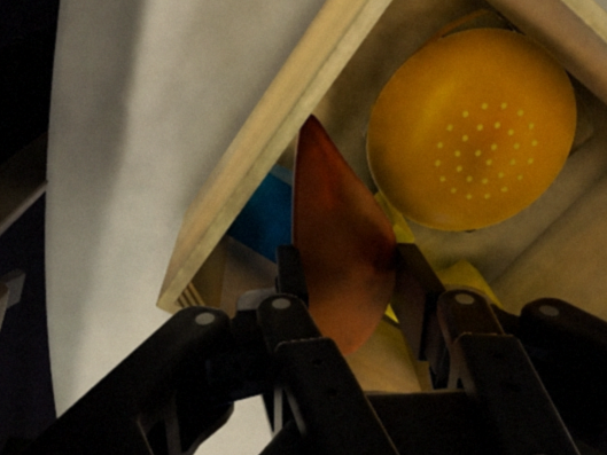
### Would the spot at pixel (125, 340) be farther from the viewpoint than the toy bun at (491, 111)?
Yes.

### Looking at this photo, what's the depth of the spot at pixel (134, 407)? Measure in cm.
Depth: 8.9 centimetres.

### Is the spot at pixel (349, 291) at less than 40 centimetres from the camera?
Yes.

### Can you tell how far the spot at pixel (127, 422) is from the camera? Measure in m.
Roughly 0.085 metres from the viewpoint.

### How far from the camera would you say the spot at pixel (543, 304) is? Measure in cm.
Estimated at 12.7 centimetres.

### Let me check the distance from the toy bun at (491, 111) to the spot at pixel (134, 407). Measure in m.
About 0.133 metres apart.

